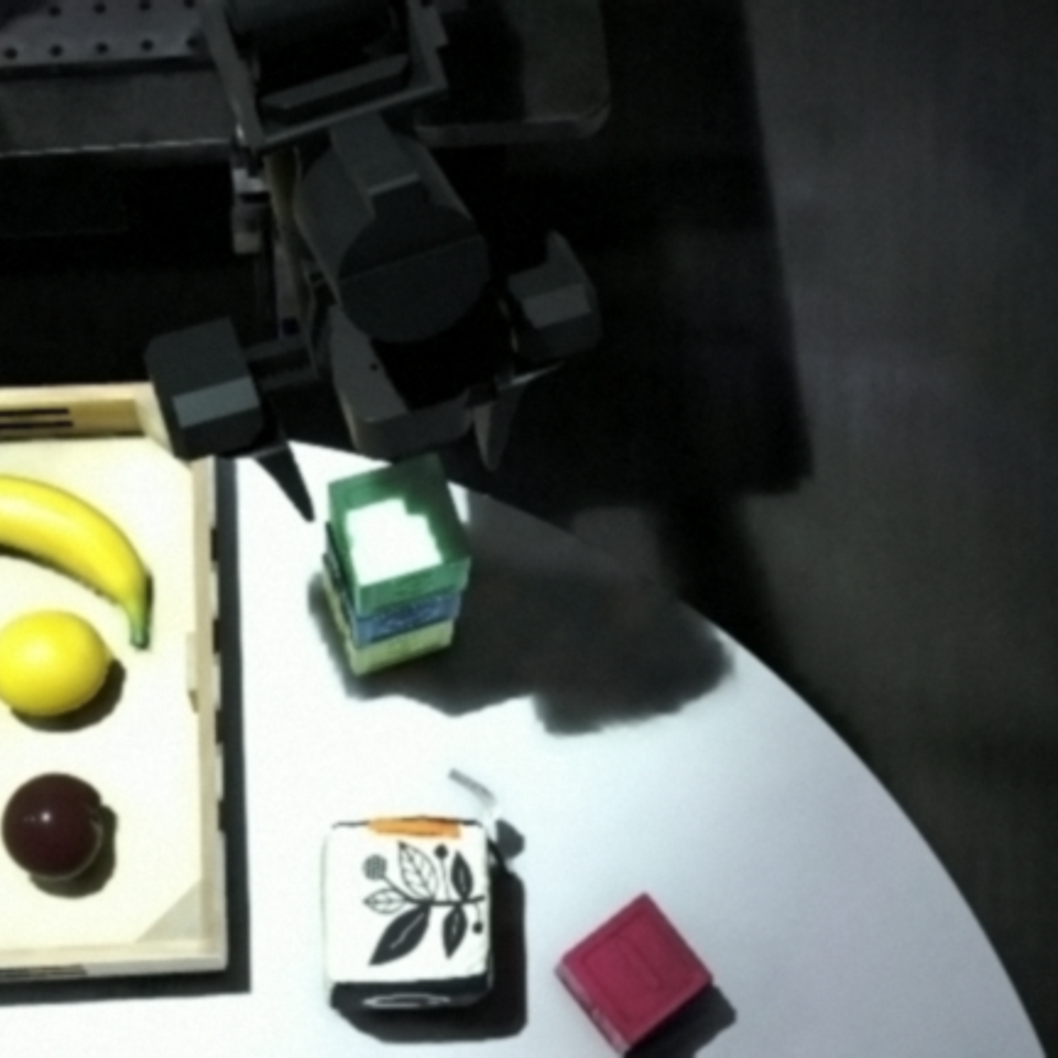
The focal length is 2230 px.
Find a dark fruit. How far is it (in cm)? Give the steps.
Position in the image: (69, 831)
Edge pixels: (51, 772), (51, 879)
Size in pixels = 879 - 772 = 107 px
Physical size ≈ 5.2 cm
Distance from the camera = focal length * physical size / size in pixels = 2230 * 5.2 / 107 = 108.4 cm
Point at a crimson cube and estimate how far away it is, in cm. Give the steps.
Position in the image: (618, 1000)
Edge pixels: (595, 928), (665, 1016)
Size in pixels = sqrt((665 - 595)^2 + (1016 - 928)^2) = 112 px
Physical size ≈ 5.3 cm
Distance from the camera = focal length * physical size / size in pixels = 2230 * 5.3 / 112 = 105.5 cm
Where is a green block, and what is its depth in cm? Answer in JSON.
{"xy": [412, 508], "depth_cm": 102.2}
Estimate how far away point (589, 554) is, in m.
1.184
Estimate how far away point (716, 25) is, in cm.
209.8
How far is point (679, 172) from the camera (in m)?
2.049
